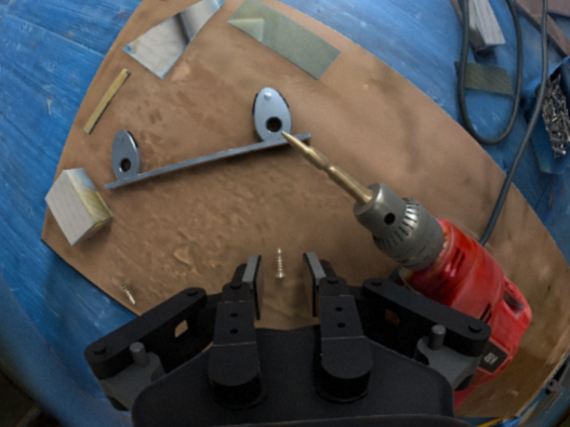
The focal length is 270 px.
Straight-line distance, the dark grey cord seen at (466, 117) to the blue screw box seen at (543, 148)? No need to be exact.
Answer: 0.11 meters
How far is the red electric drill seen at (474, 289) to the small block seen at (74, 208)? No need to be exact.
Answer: 0.24 meters
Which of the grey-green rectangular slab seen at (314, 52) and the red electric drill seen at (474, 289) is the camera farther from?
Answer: The grey-green rectangular slab
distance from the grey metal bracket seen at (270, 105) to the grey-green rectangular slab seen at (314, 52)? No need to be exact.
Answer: 0.04 meters
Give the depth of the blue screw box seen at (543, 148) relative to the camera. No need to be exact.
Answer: 0.16 meters
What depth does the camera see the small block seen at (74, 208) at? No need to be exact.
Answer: 0.13 meters
